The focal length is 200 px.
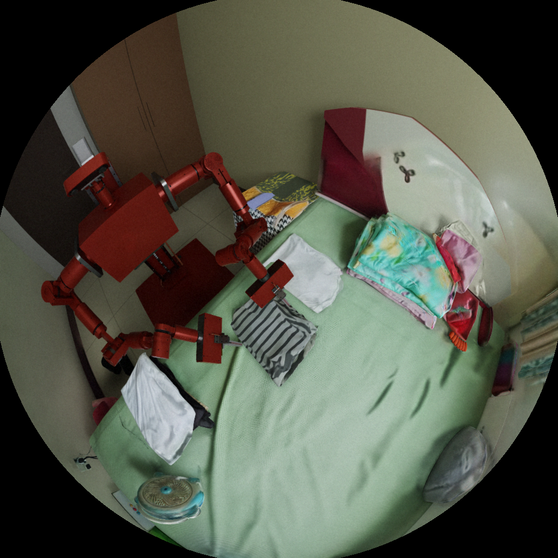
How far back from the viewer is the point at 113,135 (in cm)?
81.6

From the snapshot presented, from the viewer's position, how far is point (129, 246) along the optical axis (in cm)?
52.0

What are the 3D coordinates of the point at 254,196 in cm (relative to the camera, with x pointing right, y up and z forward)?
(-14.7, 49.7, 111.8)

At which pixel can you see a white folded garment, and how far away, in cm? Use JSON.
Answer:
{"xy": [314, 276], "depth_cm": 84.3}

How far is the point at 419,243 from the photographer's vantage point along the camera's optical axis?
72.2 centimetres

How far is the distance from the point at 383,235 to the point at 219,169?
0.695 metres

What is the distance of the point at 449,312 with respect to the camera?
2.260 feet

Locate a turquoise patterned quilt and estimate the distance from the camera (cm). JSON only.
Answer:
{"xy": [405, 274], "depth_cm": 69.3}

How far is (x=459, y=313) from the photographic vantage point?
677 mm

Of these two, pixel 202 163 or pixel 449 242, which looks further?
pixel 449 242

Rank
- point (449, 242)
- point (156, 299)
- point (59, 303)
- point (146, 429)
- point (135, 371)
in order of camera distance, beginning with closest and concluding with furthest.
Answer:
point (59, 303)
point (146, 429)
point (135, 371)
point (449, 242)
point (156, 299)

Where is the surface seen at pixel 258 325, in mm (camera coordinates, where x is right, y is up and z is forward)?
(-78, -178, 735)

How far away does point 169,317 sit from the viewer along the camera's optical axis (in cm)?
98.8

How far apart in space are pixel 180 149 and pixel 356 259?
5.869 ft

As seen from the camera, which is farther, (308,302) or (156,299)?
(156,299)

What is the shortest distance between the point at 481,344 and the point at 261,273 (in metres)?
1.183

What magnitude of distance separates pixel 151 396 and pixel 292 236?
93.0 cm

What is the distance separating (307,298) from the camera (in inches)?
31.22

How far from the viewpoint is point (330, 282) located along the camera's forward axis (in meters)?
0.826
